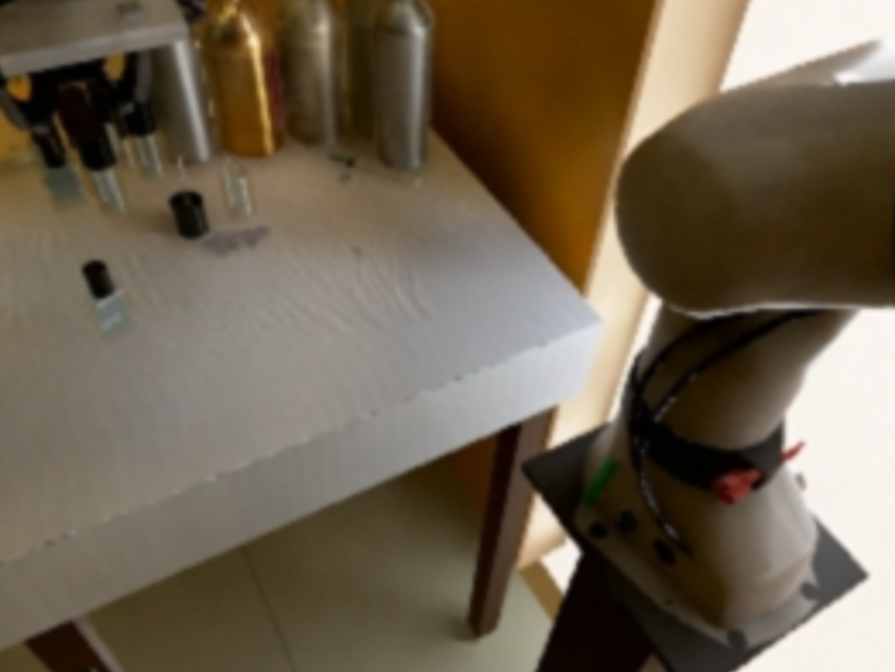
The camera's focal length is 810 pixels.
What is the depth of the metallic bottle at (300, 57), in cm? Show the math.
Physical span ≈ 6.9 cm
Edge pixels: (277, 59), (342, 56)
Span in pixels = sqrt((342 - 277)^2 + (59 - 56)^2) = 65 px
Depth = focal length * physical span / span in pixels = 810 * 6.9 / 65 = 86.0 cm
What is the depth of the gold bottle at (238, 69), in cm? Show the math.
Physical span ≈ 7.4 cm
Edge pixels: (205, 75), (277, 64)
Span in pixels = sqrt((277 - 205)^2 + (75 - 64)^2) = 73 px
Depth = focal length * physical span / span in pixels = 810 * 7.4 / 73 = 82.1 cm
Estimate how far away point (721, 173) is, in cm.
35.6
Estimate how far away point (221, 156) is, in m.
0.919
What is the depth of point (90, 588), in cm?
67.5
